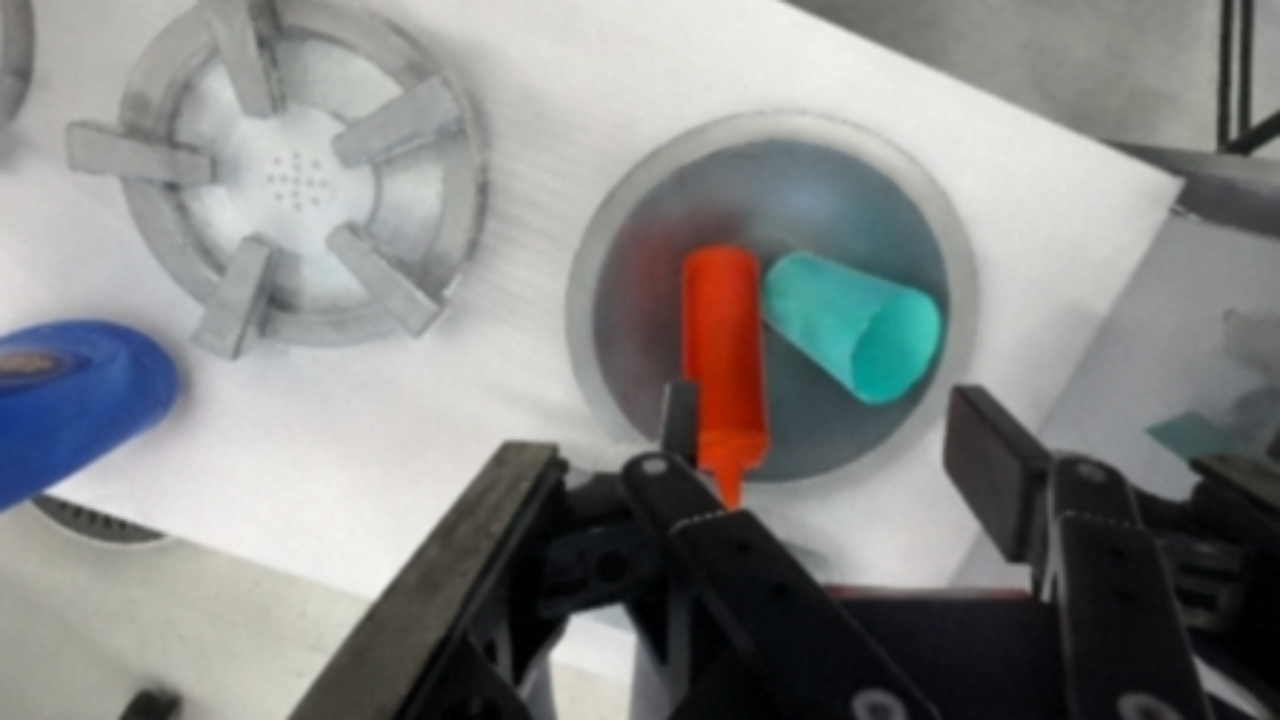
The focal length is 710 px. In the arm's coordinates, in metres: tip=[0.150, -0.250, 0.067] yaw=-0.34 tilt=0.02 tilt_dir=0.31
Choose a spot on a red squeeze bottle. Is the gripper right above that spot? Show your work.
Red squeeze bottle: at (730, 395)
Spot straight below the gripper: (756, 263)
Offset right in the picture ≈ -0.013 m
Offset up in the picture ≈ -0.043 m
Picture right, in the arm's axes = (cos(yaw), sin(yaw)) = (cos(-0.34), sin(-0.34)) = (0.943, -0.333)
Picture up, in the arm's axes = (-sin(yaw), cos(yaw)) = (0.333, 0.943)
Move = offset right × picture right + offset up × picture up = -0.013 × (0.943, -0.333) + (-0.043) × (0.333, 0.943) = (-0.027, -0.036) m
New position = tip + move = (0.150, -0.250) + (-0.027, -0.036) = (0.123, -0.286) m
Length of the move = √((-0.027)² + (-0.036)²) = 0.045 m
Lined up (within 0.02 m)? 0.045 ≥ 0.02, so no
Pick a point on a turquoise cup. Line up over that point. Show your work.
Turquoise cup: at (892, 318)
Spot straight below the gripper: (756, 263)
Offset right in the picture ≈ 0.059 m
Offset up in the picture ≈ -0.019 m
Picture right, in the arm's axes = (cos(yaw), sin(yaw)) = (cos(-0.34), sin(-0.34)) = (0.943, -0.333)
Picture up, in the arm's axes = (-sin(yaw), cos(yaw)) = (0.333, 0.943)
Move = offset right × picture right + offset up × picture up = 0.059 × (0.943, -0.333) + (-0.019) × (0.333, 0.943) = (0.049, -0.038) m
New position = tip + move = (0.150, -0.250) + (0.049, -0.038) = (0.199, -0.288) m
Length of the move = √(0.049² + (-0.038)²) = 0.062 m
Lined up already (within 0.02 m)? 0.062 ≥ 0.02, so no
